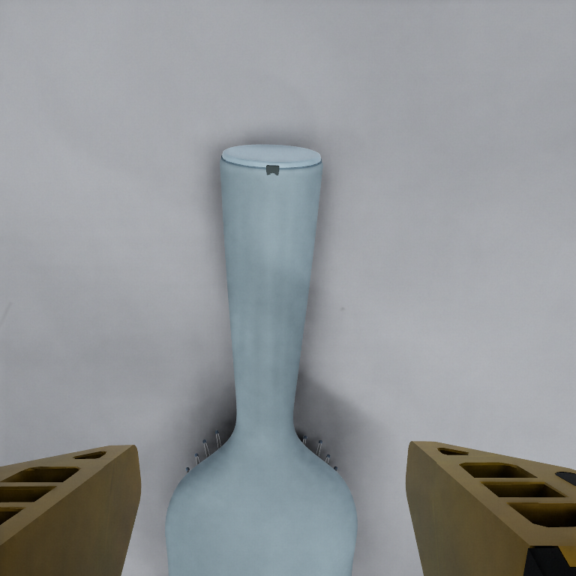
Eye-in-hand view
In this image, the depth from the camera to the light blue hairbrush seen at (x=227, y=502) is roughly 20.5 cm.
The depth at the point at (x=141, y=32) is 17.2 cm.
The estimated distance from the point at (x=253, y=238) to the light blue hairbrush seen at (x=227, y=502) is 9.6 cm.
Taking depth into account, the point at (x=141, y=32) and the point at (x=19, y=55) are 3.7 cm apart.
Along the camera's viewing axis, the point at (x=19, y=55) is 17.5 cm out.
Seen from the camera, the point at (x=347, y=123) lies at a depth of 18.3 cm.
